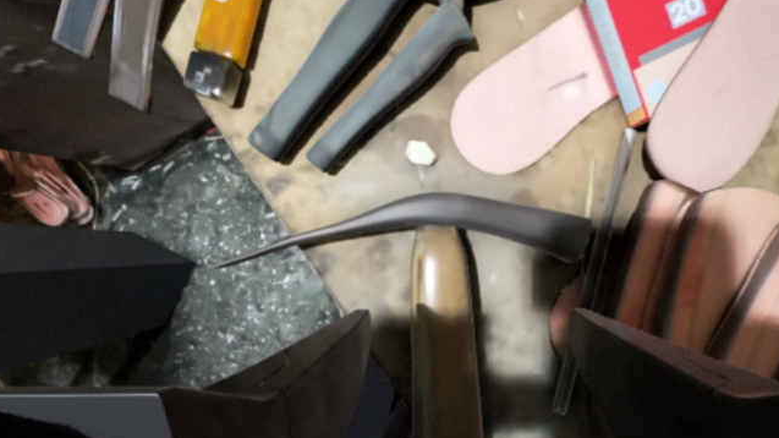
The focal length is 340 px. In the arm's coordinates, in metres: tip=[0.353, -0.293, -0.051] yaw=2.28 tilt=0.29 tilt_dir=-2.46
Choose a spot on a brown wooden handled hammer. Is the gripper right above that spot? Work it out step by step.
Brown wooden handled hammer: at (448, 372)
Spot straight below the gripper: (460, 306)
Error right in the picture ≈ -0.005 m
Error up in the picture ≈ -0.027 m
Picture right, in the arm's axes = (cos(yaw), sin(yaw)) = (cos(2.28), sin(2.28)) = (-0.651, 0.759)
Picture up, in the arm's axes = (-sin(yaw), cos(yaw)) = (-0.759, -0.651)
Move = error right × picture right + error up × picture up = -0.005 × (-0.651, 0.759) + (-0.027) × (-0.759, -0.651) = (0.024, 0.014) m
New position = tip + move = (0.353, -0.293) + (0.024, 0.014) = (0.377, -0.279) m
Length of the move = √(0.024² + 0.014²) = 0.028 m
Lined up (within 0.02 m)? 0.028 ≥ 0.02, so no
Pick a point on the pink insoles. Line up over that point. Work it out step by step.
Pink insoles: at (719, 98)
Spot straight below the gripper: (460, 306)
Error right in the picture ≈ 0.113 m
Error up in the picture ≈ 0.089 m
Picture right, in the arm's axes = (cos(yaw), sin(yaw)) = (cos(2.28), sin(2.28)) = (-0.651, 0.759)
Picture up, in the arm's axes = (-sin(yaw), cos(yaw)) = (-0.759, -0.651)
Move = error right × picture right + error up × picture up = 0.113 × (-0.651, 0.759) + 0.089 × (-0.759, -0.651) = (-0.141, 0.028) m
New position = tip + move = (0.353, -0.293) + (-0.141, 0.028) = (0.212, -0.265) m
Length of the move = √((-0.141)² + 0.028²) = 0.144 m
Lined up before the move (within 0.02 m)? 0.144 ≥ 0.02, so no
